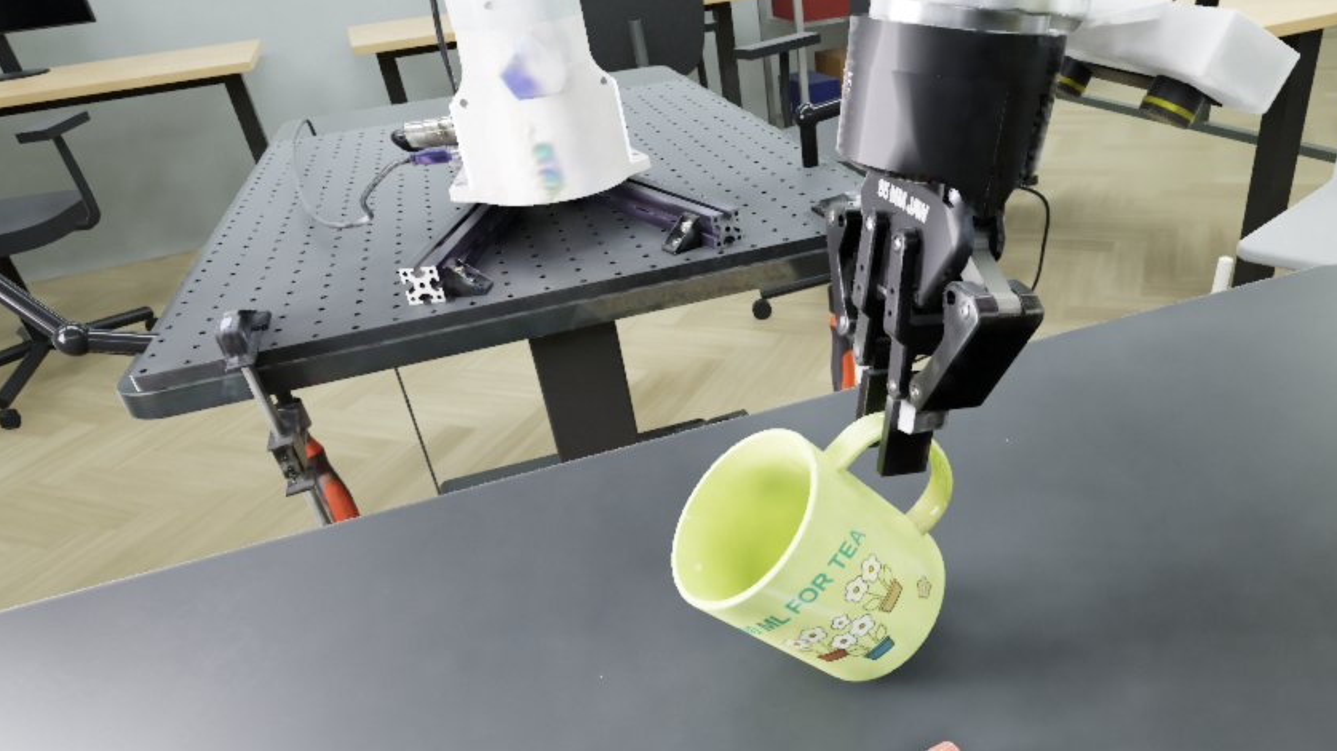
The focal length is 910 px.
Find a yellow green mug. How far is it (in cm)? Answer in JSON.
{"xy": [809, 556], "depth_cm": 36.2}
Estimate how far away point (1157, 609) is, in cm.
46.0
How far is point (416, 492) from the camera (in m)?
1.993
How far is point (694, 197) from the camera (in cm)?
83.5
